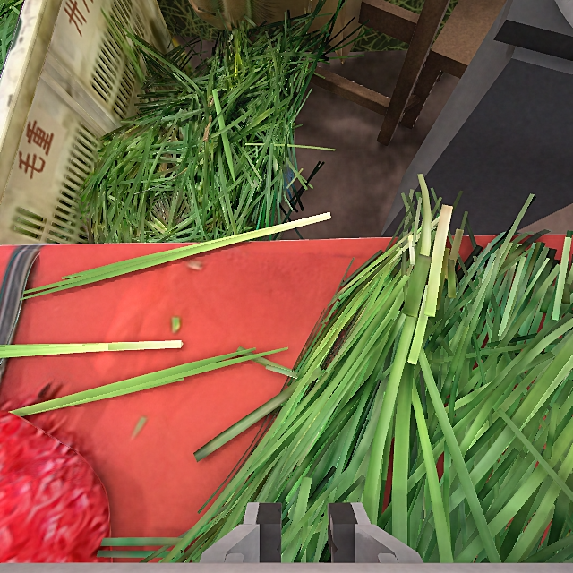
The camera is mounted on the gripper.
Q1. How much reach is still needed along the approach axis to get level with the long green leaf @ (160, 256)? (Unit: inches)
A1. Along the gripper's pointing direction, the long green leaf @ (160, 256) lies ahead of the fingertips by 4.5 in.

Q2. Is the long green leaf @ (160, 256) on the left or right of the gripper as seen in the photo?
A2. The long green leaf @ (160, 256) lies to the gripper's left.

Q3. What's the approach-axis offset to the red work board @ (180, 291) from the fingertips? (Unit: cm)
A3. Projected onto the approach axis, the distance from the fingertips to the red work board @ (180, 291) comes to 11.4 cm.

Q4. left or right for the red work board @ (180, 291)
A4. The side of the gripper that the red work board @ (180, 291) is on is the left.

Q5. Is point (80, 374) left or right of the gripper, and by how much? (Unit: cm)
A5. With respect to the gripper tips, the lateral displacement of point (80, 374) is 17.5 cm to the left.

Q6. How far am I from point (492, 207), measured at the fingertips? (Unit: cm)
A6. Point (492, 207) lies roughly 39.3 cm from the fingertips.

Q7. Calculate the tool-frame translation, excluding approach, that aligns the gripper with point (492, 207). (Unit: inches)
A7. The in-plane displacement from the gripper axis to point (492, 207) amounts to 9.4 in to the right and 8.6 in up.

